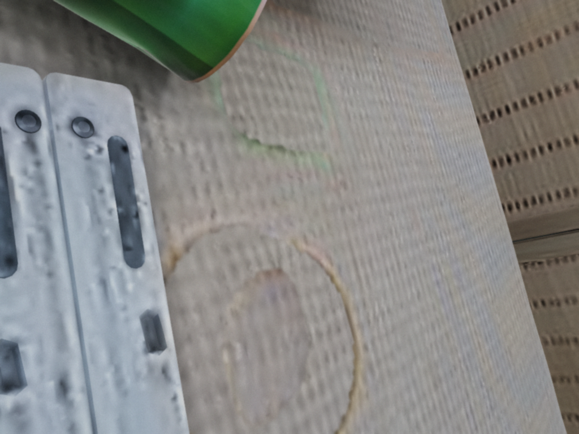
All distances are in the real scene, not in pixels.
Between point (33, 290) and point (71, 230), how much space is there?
0.070 ft

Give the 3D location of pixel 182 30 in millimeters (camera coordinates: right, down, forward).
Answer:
(-38, -66, 166)

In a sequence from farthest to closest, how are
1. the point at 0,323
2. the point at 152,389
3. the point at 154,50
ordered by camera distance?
the point at 154,50
the point at 152,389
the point at 0,323

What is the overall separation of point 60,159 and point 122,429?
3.43 inches

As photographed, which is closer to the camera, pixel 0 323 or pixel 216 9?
pixel 0 323

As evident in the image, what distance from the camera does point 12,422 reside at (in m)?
0.126

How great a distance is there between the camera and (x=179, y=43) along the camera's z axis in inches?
6.71

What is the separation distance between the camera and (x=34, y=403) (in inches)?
5.14

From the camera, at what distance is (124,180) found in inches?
6.49

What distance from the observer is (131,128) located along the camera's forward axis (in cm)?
17.3

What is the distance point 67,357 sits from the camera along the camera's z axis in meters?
0.139

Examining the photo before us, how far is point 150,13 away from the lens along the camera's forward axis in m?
0.159

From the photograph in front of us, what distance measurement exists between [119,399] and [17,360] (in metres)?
0.032

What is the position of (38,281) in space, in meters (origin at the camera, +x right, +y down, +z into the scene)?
(-0.074, 0.019, 0.138)

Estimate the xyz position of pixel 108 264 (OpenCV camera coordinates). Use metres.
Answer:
(-0.059, 0.016, 0.155)

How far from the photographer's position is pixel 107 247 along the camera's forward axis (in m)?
0.156

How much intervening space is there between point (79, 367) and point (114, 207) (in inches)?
2.05

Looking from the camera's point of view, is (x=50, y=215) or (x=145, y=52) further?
(x=145, y=52)

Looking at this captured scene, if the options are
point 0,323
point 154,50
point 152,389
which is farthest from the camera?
point 154,50

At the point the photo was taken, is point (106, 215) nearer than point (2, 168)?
No

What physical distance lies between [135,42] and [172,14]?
0.023 m

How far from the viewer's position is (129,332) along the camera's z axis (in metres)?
0.155
